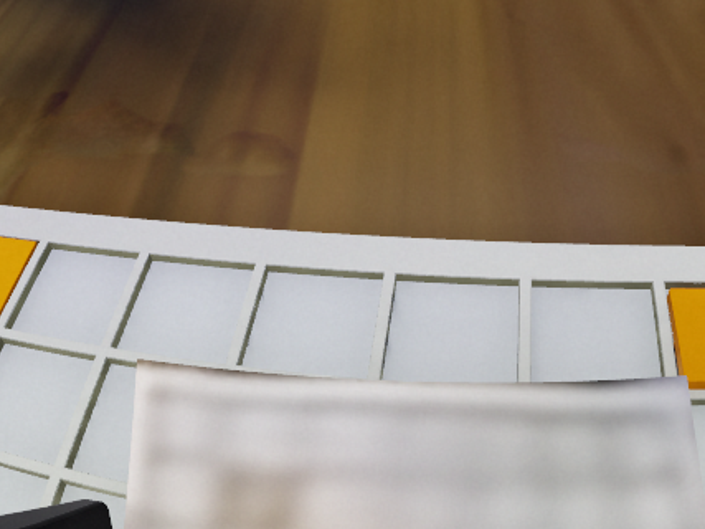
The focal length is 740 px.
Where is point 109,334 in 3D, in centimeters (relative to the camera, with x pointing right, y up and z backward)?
(-5.4, -1.7, -15.9)

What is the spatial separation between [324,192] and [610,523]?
0.406 feet

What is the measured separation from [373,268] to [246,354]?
3.4cm

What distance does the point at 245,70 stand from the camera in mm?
227

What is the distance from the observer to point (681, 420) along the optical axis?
0.292 feet

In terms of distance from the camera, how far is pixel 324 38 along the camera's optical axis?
0.770 ft

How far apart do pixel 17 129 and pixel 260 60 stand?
3.29 inches

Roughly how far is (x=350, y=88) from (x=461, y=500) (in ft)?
0.502

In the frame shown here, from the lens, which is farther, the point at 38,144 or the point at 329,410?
the point at 38,144

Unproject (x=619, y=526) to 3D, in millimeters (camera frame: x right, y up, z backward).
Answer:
(31, -33, -82)

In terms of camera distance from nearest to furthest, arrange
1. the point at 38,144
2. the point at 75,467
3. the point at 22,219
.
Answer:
the point at 75,467 → the point at 22,219 → the point at 38,144

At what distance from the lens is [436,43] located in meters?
0.227

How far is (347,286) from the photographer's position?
166 mm

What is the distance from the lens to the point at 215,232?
176 mm

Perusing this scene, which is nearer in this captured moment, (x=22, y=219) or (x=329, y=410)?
(x=329, y=410)

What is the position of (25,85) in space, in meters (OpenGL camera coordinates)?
(-0.116, 0.058, -0.236)

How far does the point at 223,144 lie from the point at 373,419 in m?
0.129

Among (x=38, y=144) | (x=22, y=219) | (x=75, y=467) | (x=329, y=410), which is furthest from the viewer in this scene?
(x=38, y=144)

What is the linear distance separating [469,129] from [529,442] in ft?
0.407

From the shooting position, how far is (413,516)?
0.087 metres

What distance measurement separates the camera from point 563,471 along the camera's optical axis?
88 mm

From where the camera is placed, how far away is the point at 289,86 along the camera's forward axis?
0.720ft
